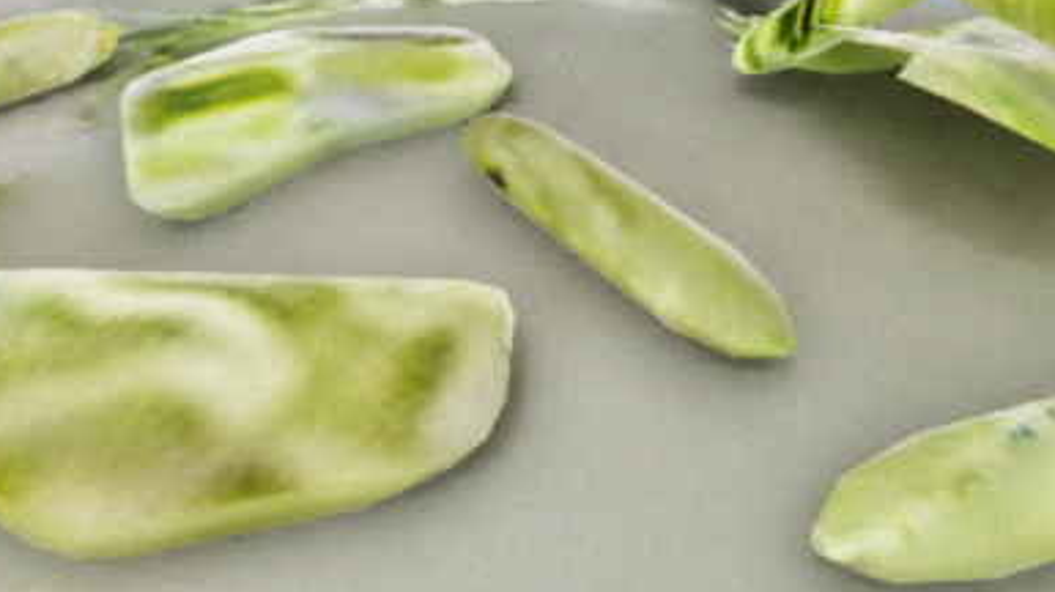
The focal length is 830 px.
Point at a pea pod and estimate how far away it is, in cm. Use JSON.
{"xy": [667, 245], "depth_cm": 9.4}
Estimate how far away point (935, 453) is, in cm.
7.0
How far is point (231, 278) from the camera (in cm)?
9.2
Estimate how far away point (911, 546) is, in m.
0.07
